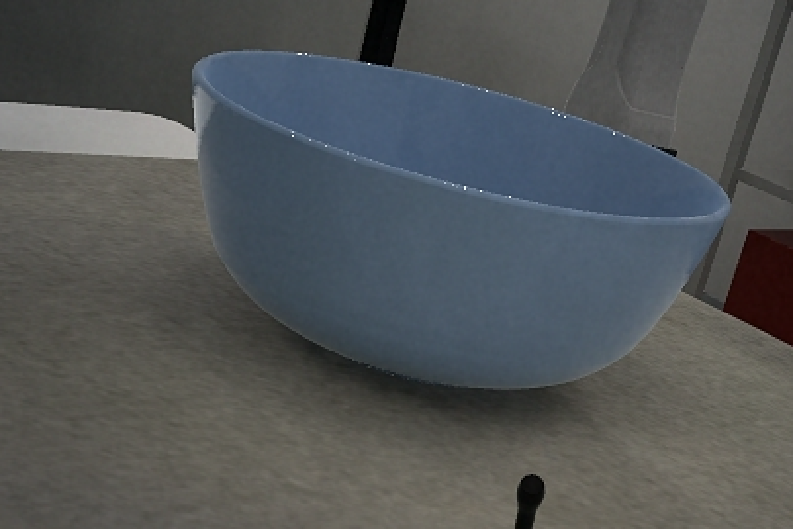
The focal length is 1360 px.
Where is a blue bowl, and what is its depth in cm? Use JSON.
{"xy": [367, 194], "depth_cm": 41.1}
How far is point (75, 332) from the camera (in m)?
0.446
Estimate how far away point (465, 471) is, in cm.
42.2
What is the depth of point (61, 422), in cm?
38.3
